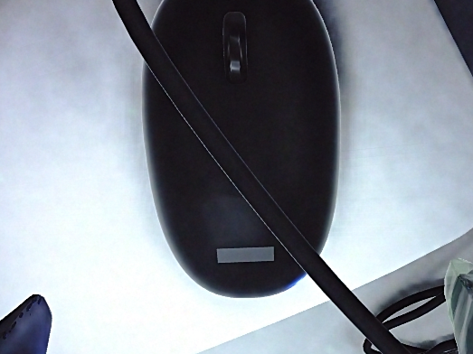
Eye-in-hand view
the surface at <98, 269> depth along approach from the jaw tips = 7 centimeters
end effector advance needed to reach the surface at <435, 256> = 12 centimeters
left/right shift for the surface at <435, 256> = 9 centimeters to the right
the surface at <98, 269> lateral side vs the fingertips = Left
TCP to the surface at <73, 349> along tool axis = 6 centimeters
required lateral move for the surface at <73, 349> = Left
